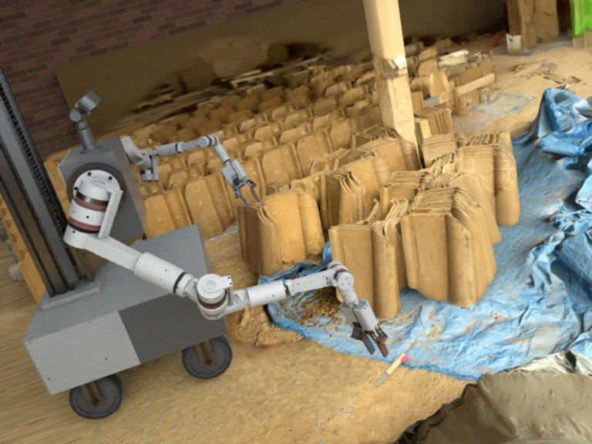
Estimate the distance between the camera and the surface at column 443, row 253. Use a full sentence. Answer: The surface at column 443, row 253 is at a depth of 191 centimeters.
What's the distance from my viewpoint to the brown clay tile seen at column 256, row 227? Use a full sentence. Answer: From the look of it, the brown clay tile seen at column 256, row 227 is 247 centimeters from the camera.
Compared with the surface at column 104, row 159, is the surface at column 538, row 160 farther from the camera? Return a boolean. Answer: true
The surface at column 306, row 267 or the surface at column 554, row 124, farther from camera? Use a full sentence. Answer: Between the surface at column 306, row 267 and the surface at column 554, row 124, the object deeper in the scene is the surface at column 554, row 124.
Checking: how far is the surface at column 395, row 33 from my camera right now? Use a full sentence. Answer: In this image, the depth of the surface at column 395, row 33 is roughly 296 centimeters.
How far apart are the surface at column 554, row 124 and the brown clay tile seen at column 256, row 227 in real space, point to point? Use a full sentence. Answer: distance from the surface at column 554, row 124 to the brown clay tile seen at column 256, row 227 is roughly 159 centimeters
